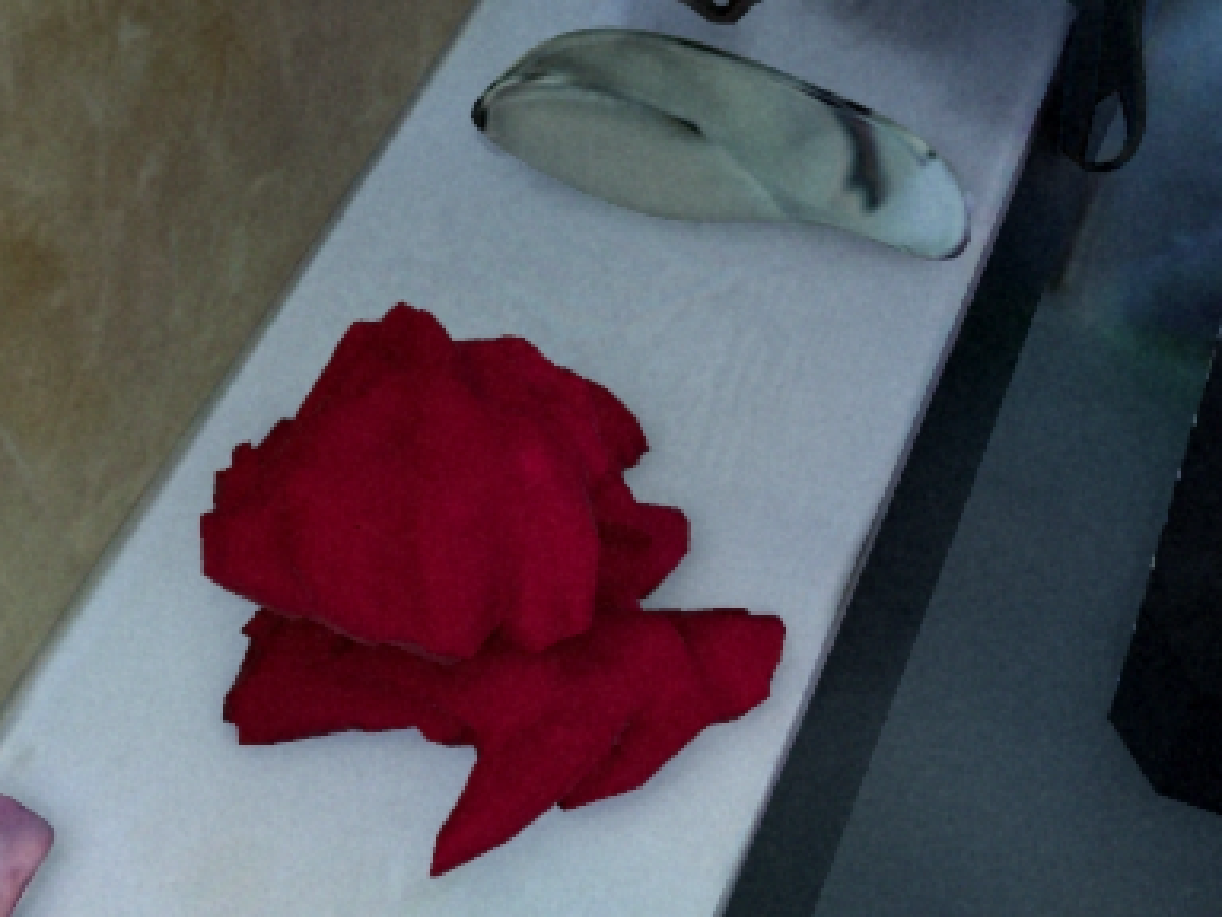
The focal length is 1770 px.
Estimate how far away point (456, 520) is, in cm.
85.1
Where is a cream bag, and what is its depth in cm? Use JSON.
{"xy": [860, 170], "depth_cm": 110.6}
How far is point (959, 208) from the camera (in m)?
1.114
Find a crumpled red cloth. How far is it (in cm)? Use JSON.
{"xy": [555, 717], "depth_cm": 85.8}
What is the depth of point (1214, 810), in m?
1.639
